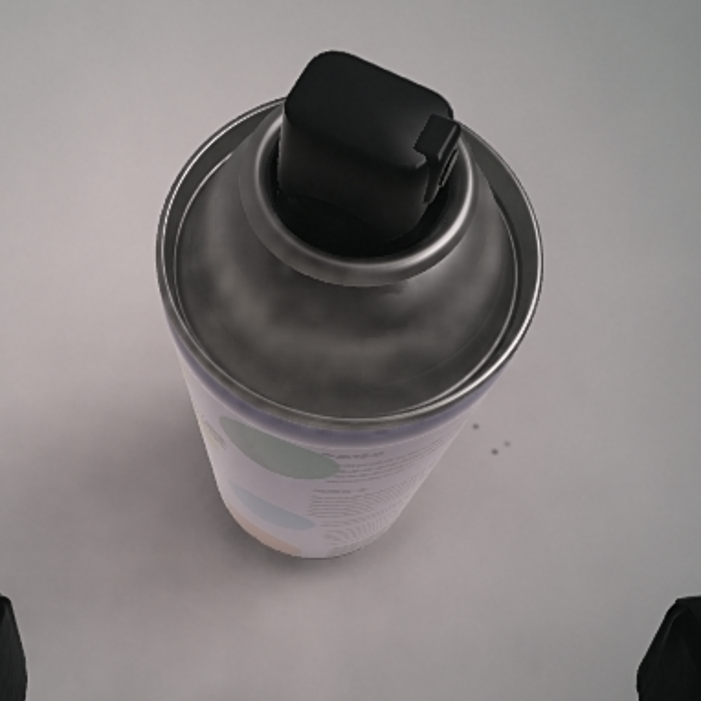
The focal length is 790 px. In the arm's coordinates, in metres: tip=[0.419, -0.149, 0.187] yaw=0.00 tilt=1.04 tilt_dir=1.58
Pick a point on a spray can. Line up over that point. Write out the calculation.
Spray can: pixel (327, 281)
Spot straight below the gripper: (307, 659)
Gap right in the picture ≈ -0.002 m
Gap up in the picture ≈ 0.042 m
Picture right, in the arm's axes = (cos(yaw), sin(yaw)) = (cos(0.00), sin(0.00)) = (1.000, 0.000)
Picture up, in the arm's axes = (-sin(yaw), cos(yaw)) = (0.000, 1.000)
Move = gap right · picture right + gap up · picture up = -0.002 · (1.000, 0.000) + 0.042 · (0.000, 1.000) = (-0.002, 0.042) m
New position = tip + move = (0.419, -0.149) + (-0.002, 0.042) = (0.417, -0.107) m
Distance to move = √((-0.002)² + 0.042²) = 0.042 m
Lined up already (within 0.02 m)? 0.042 ≥ 0.02, so no
